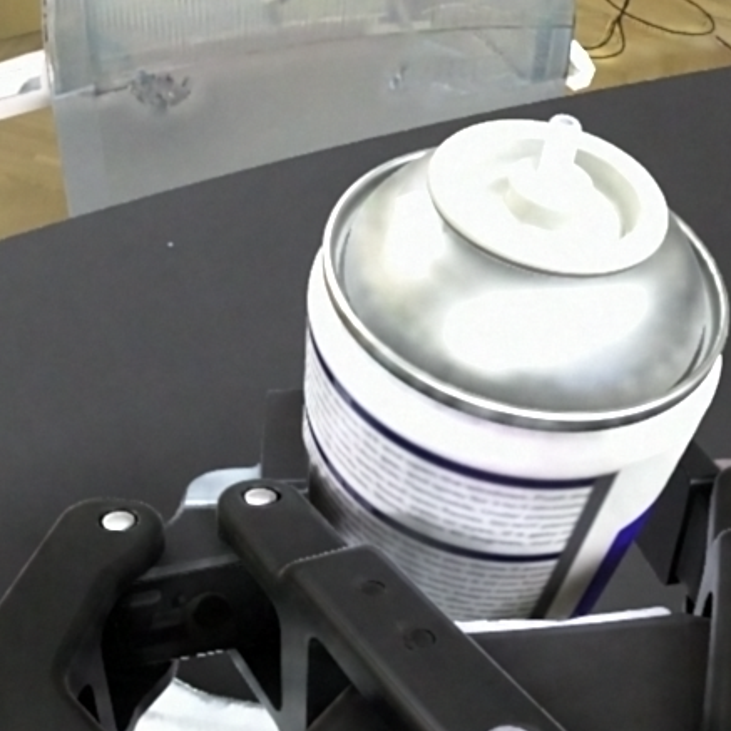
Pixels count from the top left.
how far between the spot at (266, 626) and the spot at (116, 256)
Report lengths in cm.
The actual distance between the spot at (266, 626) and the spot at (116, 256) is close to 35.9 cm.
how far between the spot at (562, 567) and the spot at (579, 546)
Report lengths in cm.
The actual distance between the spot at (562, 567) and the spot at (579, 546) is close to 0.6 cm.
how far between the spot at (437, 342) and the spot at (539, 310)
Report lengths in cm.
The actual distance between the spot at (437, 342) and the spot at (539, 310) is close to 1.2 cm.
Please compare the spot at (116, 256) and the spot at (437, 342) and say which is nearer to the camera.
From the camera's viewpoint, the closer of the spot at (116, 256) and the spot at (437, 342) is the spot at (437, 342).
What depth does the camera see the spot at (562, 567) at, in cm?
Relative to the camera, the spot at (562, 567) sits at a depth of 12.2 cm.
Along the viewing direction, how far away is the spot at (579, 546), in cm?
Along the camera's viewing axis, the spot at (579, 546) is 11.9 cm out.
Figure out whether the spot at (266, 626) or the spot at (539, 310) is nearer the camera.
Depth-wise, of the spot at (539, 310) and the spot at (266, 626), the nearer is the spot at (539, 310).
Say the depth of the spot at (261, 534). Report lengths in cm.
The camera's distance to the spot at (261, 534) comes out to 11.0 cm.
